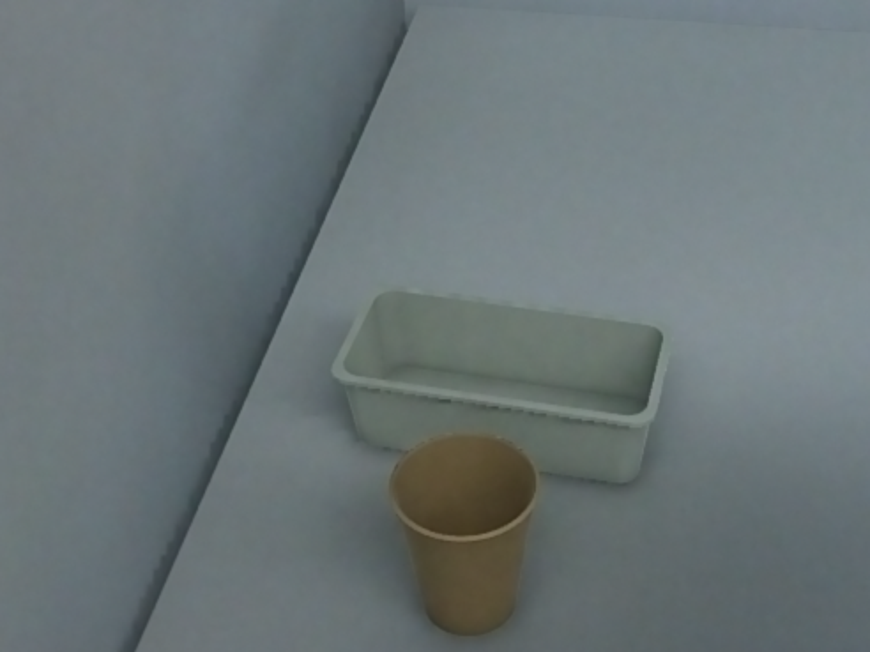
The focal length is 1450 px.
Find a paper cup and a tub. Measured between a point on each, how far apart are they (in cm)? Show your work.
Paper cup: at (462, 534), depth ≈ 80.7 cm
Tub: at (554, 357), depth ≈ 91.7 cm
Offset in the image plane ≈ 10.8 cm
Depth offset = 91.7 - 80.7 = 11.0 cm
Total distance = √(offset in the image plane² + depth offset²) = √(10.8² + 11.0²) = 15.4 cm
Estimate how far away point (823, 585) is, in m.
0.806
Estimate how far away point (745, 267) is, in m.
1.037
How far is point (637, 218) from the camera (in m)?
1.086
